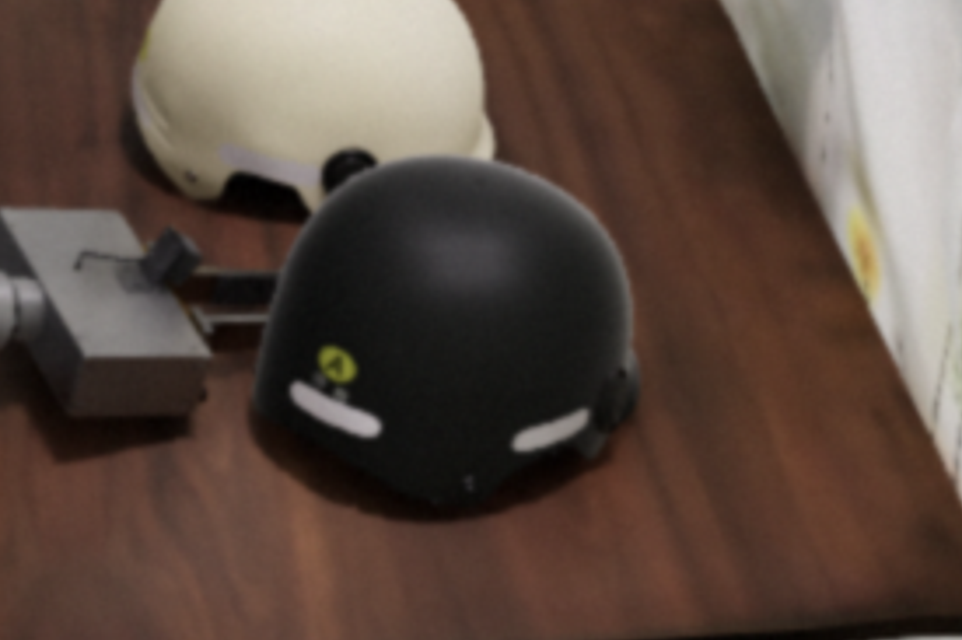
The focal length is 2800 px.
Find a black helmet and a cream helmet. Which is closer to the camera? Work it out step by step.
Black helmet: pixel (460, 358), depth ≈ 163.5 cm
Cream helmet: pixel (344, 61), depth ≈ 187.2 cm
Comparison: 163.5 < 187.2
Answer: black helmet
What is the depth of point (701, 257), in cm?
193.0
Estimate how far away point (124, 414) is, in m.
1.683
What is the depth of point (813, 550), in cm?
168.7
